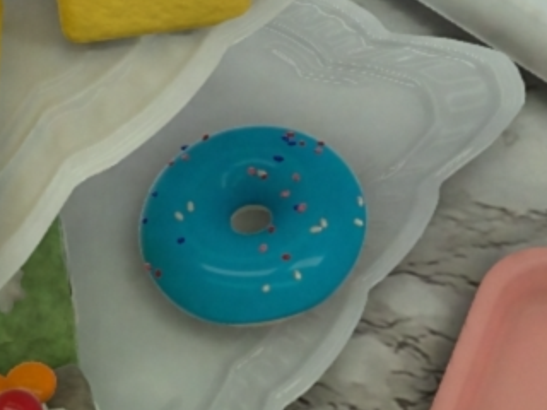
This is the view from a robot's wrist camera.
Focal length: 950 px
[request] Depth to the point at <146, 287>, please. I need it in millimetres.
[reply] ~282mm
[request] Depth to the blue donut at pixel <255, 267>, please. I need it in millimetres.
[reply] ~259mm
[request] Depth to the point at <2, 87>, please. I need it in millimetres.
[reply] ~154mm
